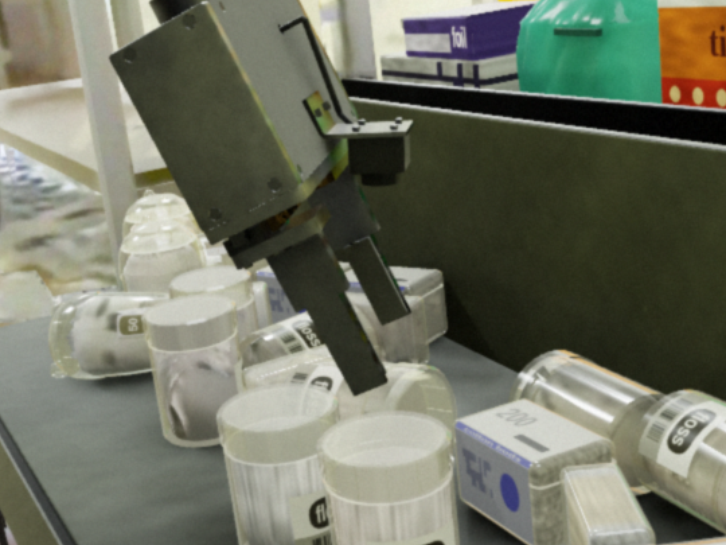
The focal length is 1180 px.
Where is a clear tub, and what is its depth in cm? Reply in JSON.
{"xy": [683, 455], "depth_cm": 57.9}
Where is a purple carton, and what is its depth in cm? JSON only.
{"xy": [432, 41], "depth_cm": 105.4}
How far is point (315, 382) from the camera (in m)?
0.675
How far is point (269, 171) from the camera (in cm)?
44.4
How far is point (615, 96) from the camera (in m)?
0.842
